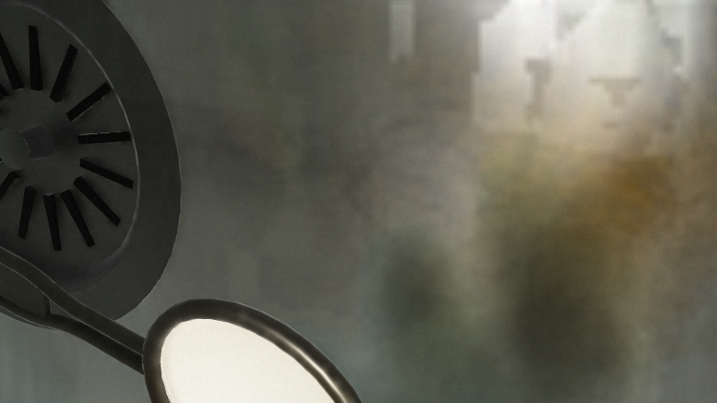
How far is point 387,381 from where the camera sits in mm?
161

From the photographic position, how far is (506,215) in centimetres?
13.7

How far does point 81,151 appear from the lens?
0.191 meters

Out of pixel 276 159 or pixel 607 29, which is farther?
pixel 276 159

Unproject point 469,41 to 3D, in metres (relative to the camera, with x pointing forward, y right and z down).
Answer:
(0.129, 0.022, -0.031)

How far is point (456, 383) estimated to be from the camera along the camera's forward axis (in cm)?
15.3

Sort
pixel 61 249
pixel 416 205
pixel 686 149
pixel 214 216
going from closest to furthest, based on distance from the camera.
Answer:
pixel 686 149
pixel 416 205
pixel 214 216
pixel 61 249

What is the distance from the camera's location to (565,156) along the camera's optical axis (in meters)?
0.128

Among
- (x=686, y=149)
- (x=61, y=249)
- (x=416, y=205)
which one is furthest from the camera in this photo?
(x=61, y=249)

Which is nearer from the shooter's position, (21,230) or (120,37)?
(120,37)

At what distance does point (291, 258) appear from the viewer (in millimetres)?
161

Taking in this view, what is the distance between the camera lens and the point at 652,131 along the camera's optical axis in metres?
0.121

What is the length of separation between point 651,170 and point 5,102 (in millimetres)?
176

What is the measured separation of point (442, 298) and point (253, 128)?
59 mm

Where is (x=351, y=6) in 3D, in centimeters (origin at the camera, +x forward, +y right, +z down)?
(13.6, -0.1, -4.0)

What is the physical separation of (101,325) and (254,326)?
3.7 centimetres

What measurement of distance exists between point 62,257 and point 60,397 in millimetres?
44

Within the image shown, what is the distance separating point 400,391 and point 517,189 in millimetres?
59

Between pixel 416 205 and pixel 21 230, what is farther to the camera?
pixel 21 230

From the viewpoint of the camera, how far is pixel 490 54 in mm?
128

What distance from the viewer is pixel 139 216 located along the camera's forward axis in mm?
175

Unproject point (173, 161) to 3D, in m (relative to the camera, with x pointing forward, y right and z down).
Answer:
(0.165, -0.046, -0.010)
